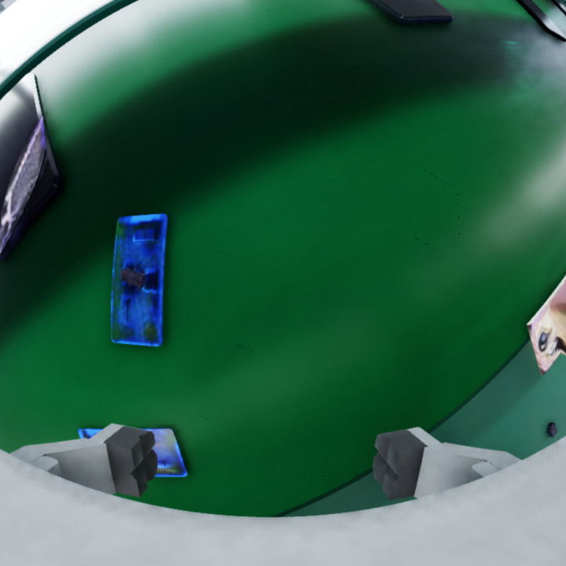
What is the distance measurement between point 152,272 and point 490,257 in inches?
7.20

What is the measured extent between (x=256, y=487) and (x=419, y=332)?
0.115 meters

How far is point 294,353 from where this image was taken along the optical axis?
0.418 ft

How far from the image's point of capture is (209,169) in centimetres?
13.4

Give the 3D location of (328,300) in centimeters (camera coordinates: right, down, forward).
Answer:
(2.1, 0.8, 13.0)

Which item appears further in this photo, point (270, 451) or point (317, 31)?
point (317, 31)

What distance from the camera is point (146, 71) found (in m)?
0.141

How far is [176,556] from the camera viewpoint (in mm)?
21

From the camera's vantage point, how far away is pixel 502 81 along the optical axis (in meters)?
0.148

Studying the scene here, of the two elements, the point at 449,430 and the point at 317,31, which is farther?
the point at 317,31

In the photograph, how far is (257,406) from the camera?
0.125m

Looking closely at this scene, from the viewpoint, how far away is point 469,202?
0.136 m

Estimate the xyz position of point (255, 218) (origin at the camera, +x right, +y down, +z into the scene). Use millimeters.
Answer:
(-13, -31, 132)

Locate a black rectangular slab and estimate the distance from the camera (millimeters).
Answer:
(412, 8), 141 millimeters

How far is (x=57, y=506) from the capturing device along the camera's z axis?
0.073 feet

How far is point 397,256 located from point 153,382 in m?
0.136

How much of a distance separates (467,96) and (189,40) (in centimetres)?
20.4
